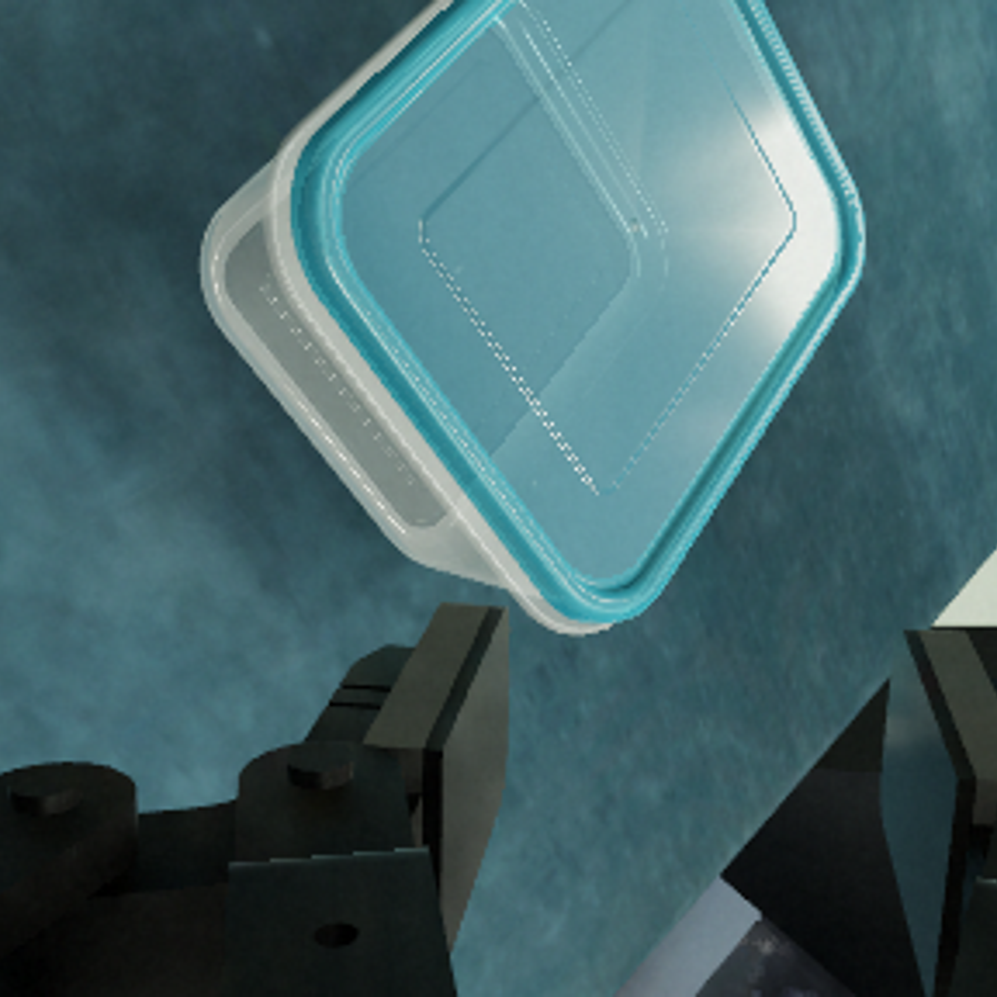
**Question:** What's the sideways correction so the jaws line up with the clear plastic container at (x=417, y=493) (centimeters)? No need to be exact. Positive means left.
**Answer:** +6

**Question:** What forward distance along the gripper's pointing direction separates the fingertips from the teal lid at (x=642, y=323) (centimeters)? No need to be exact.
**Answer:** 16

**Question:** If the gripper were to line up with the teal lid at (x=642, y=323), would it shift left or right?
**Answer:** left

**Question:** Where along the depth axis is the clear plastic container, counting from the camera (centimeters)? No need to be exact.
**Answer:** 29

